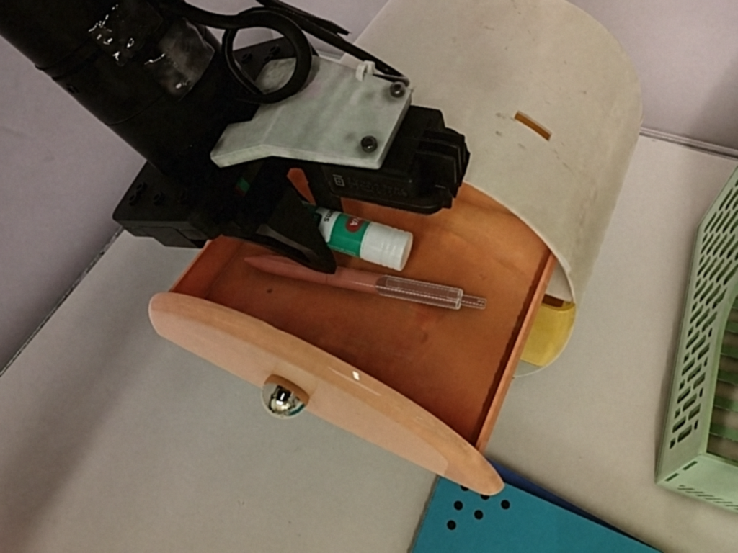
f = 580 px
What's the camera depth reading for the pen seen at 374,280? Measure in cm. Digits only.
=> 33.6
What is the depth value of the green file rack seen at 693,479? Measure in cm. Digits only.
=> 39.9
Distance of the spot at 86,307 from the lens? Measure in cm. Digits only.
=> 57.6
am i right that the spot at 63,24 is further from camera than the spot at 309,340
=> No
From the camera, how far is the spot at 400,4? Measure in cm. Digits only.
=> 38.7
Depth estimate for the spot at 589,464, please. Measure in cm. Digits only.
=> 45.1
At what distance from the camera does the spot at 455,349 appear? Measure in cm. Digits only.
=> 32.1
